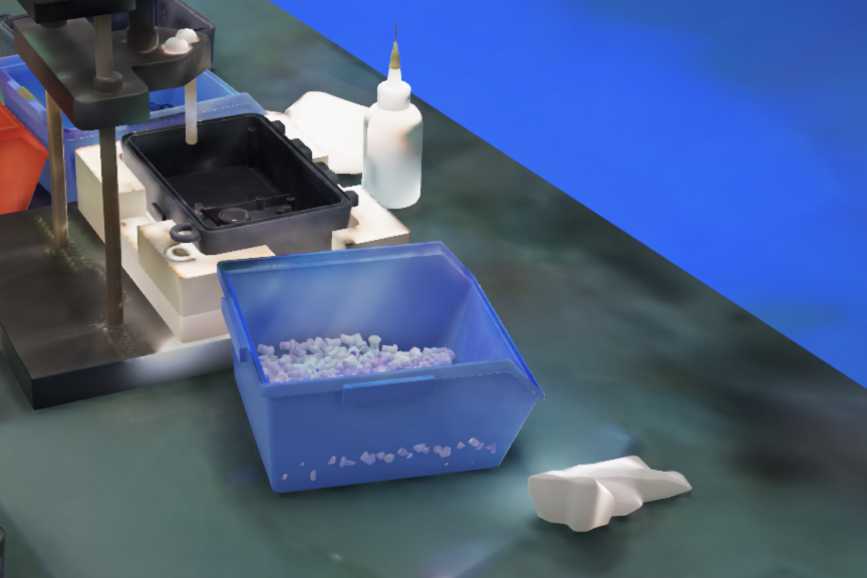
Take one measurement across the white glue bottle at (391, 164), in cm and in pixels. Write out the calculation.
Actual size ≈ 6.3 cm
Endpoints: (390, 208), (393, 111)
Size in the image = √((393 - 390)² + (208 - 111)²) = 97 px
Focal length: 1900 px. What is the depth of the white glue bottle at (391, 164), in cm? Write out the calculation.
Depth = focal length × actual size / size in the image = 1900 × 6.3 / 97 = 123.4 cm
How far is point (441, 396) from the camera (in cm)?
90.8
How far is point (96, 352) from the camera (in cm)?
99.3
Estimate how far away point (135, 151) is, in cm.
109.6
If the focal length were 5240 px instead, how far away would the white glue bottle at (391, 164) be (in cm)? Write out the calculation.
Depth = focal length × actual size / size in the image = 5240 × 6.3 / 97 = 340.3 cm
